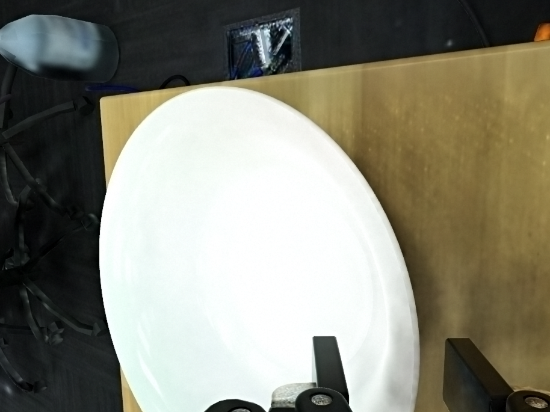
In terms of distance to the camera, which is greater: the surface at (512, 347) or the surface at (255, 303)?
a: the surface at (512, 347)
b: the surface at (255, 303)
b
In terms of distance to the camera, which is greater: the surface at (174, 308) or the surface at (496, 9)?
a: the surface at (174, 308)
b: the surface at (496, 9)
b
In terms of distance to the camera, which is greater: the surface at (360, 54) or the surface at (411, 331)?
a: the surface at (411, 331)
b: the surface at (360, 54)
b
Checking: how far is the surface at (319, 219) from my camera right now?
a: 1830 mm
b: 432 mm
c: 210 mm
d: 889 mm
c
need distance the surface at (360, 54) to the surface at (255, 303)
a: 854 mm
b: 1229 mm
a
